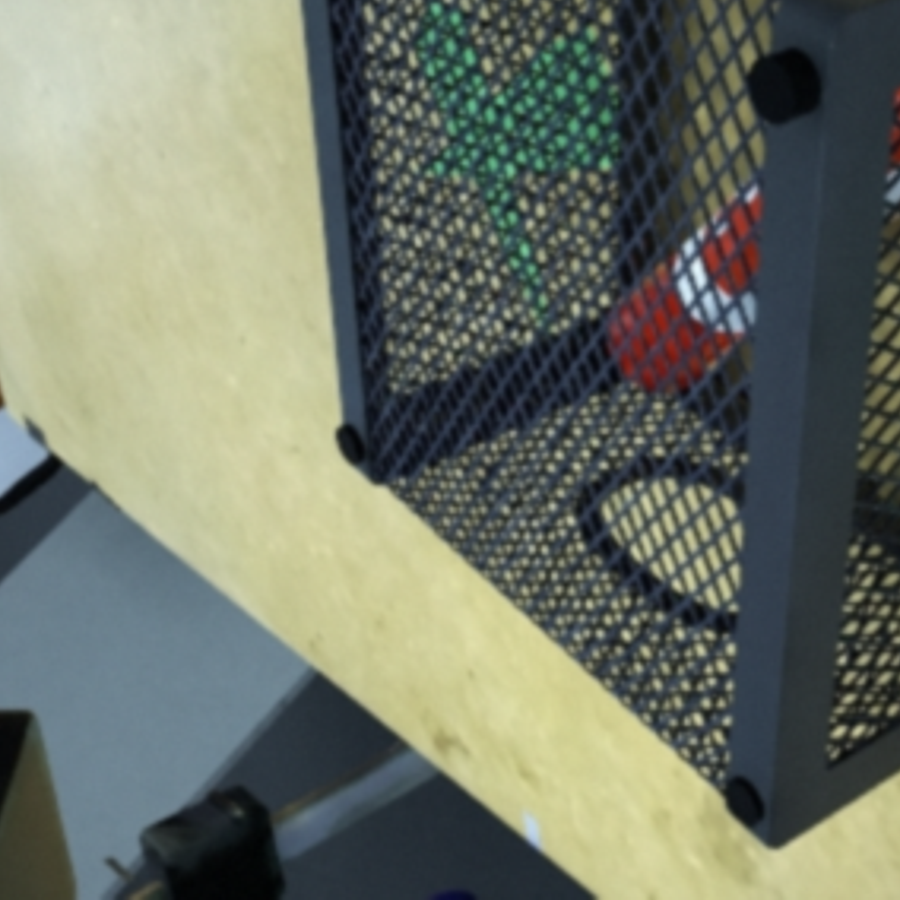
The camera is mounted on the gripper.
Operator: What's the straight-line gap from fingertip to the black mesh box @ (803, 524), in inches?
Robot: From the fingertips, the distance to the black mesh box comes to 2.5 inches.
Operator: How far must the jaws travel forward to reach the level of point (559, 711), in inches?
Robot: The fingertips would draw level with point (559, 711) after a forward move of 7.5 inches.
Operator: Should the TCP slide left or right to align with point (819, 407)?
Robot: Relative to my fingers, point (819, 407) is on my right.
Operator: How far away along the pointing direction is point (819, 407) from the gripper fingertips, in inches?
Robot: In the pointing direction, the distance still to close between the jaws and point (819, 407) is 2.1 inches.
